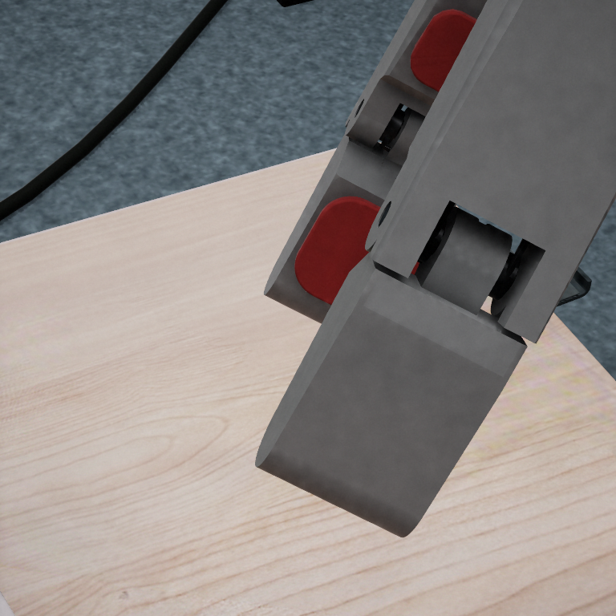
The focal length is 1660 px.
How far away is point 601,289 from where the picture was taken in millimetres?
1606

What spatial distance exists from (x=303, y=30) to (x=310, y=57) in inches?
2.19

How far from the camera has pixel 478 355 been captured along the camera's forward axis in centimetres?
32.4

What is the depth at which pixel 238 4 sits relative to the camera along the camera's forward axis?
1947 millimetres

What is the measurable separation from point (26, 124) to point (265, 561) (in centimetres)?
125.7

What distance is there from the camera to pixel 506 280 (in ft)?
1.08

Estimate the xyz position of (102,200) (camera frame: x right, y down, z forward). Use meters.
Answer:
(-0.207, -0.108, 1.668)

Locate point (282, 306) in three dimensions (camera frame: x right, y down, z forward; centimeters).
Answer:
(-1.0, 0.0, 65.8)

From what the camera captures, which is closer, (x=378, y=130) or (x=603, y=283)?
(x=378, y=130)

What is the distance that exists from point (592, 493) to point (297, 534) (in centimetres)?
10.8

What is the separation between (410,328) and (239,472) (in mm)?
280

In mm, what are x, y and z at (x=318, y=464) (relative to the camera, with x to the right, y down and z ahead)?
(2, 31, 333)

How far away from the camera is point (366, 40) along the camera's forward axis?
1.90 meters

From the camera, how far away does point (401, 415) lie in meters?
0.33

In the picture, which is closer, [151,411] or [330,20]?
[151,411]

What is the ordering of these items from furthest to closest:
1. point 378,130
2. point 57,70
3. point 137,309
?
1. point 57,70
2. point 137,309
3. point 378,130

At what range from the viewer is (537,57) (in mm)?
313

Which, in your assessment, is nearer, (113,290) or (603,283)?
(113,290)

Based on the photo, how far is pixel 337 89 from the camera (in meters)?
1.83

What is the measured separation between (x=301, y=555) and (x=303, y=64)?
134.5cm

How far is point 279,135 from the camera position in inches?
69.39

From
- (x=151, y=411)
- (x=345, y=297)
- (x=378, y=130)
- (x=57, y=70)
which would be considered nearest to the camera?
(x=345, y=297)

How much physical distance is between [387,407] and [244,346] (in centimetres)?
31.5
